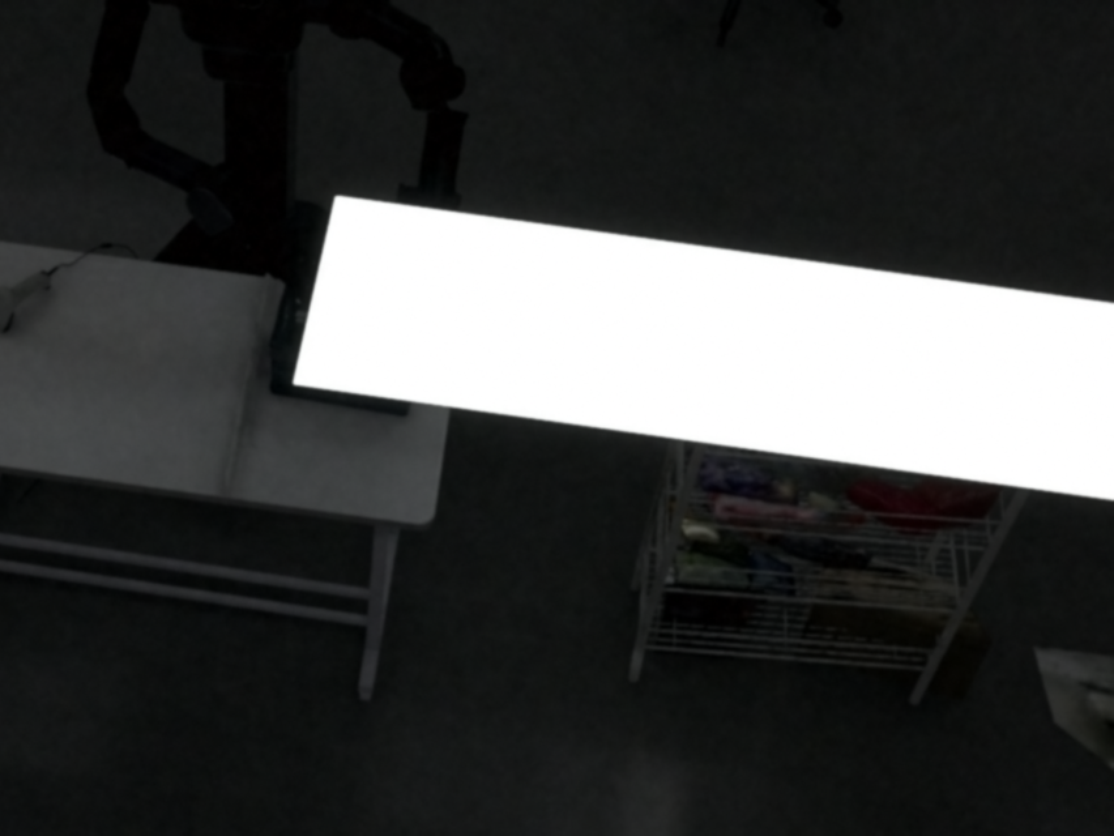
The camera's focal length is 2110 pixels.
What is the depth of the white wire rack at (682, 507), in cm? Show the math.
Real size ≈ 75.1 cm
Edges: (638, 557), (970, 603)
Size in pixels = √((970 - 638)² + (603 - 557)²) = 335 px
Depth = focal length × real size / size in pixels = 2110 × 75.1 / 335 = 473.0 cm
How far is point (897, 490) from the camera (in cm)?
445.8
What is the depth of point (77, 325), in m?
4.550
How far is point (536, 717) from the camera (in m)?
4.891
